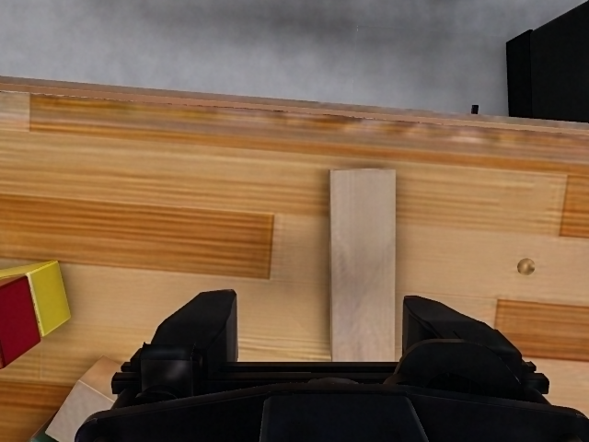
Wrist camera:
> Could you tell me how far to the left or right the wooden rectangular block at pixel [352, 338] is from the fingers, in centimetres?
The side offset from the fingertips to the wooden rectangular block at pixel [352, 338] works out to 1.9cm to the right.
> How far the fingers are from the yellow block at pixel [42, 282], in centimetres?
The separation between the fingertips and the yellow block at pixel [42, 282] measures 13.6cm.
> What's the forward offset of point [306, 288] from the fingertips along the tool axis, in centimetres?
Along the tool axis, point [306, 288] sits beyond the tool tip by 8.3cm.
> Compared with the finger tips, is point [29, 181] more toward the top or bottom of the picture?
Point [29, 181] is closer to the top edge than the finger tips.
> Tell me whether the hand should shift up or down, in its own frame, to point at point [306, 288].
To aim directly at point [306, 288], the end effector must shift, in its own frame, down.
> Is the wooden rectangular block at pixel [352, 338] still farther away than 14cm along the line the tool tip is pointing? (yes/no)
No.
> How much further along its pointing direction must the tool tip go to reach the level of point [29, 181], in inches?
Counting only the direction the gripper points, point [29, 181] is ahead of the jaw tips by 3.4in.
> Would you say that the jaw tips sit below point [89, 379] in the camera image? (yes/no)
No.
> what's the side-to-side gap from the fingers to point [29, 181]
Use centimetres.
The horizontal offset in the image from the tool tip to point [29, 181] is 13.2cm to the left.
